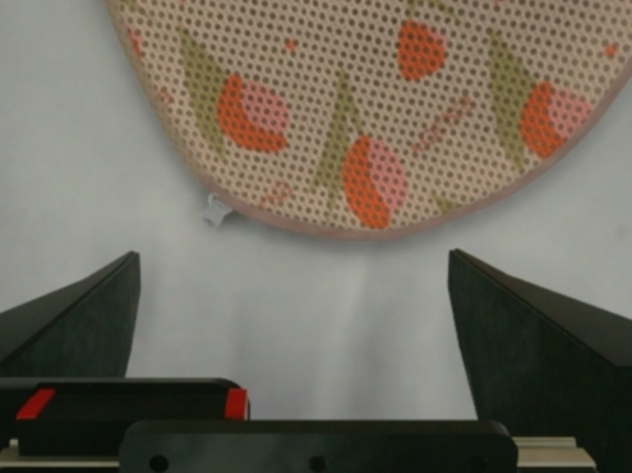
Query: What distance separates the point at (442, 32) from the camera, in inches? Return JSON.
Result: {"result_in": 7.8}
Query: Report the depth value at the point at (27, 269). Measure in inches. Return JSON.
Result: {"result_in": 10.3}
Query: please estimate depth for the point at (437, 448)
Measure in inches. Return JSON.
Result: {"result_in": 2.9}
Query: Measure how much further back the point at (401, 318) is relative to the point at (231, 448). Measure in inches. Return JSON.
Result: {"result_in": 7.4}
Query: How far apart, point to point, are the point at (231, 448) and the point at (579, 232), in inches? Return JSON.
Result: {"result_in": 8.4}
